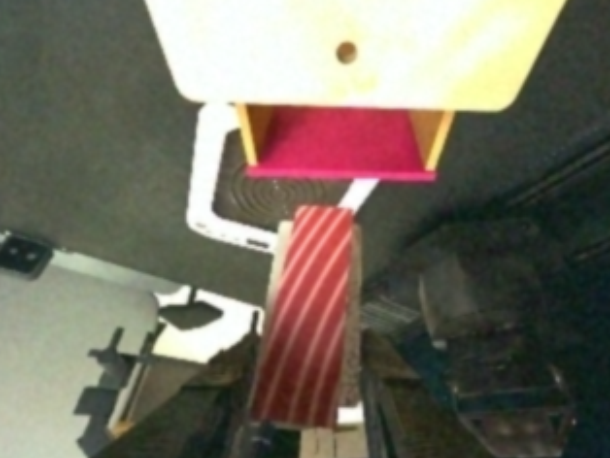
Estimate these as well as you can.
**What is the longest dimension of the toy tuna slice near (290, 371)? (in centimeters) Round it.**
7

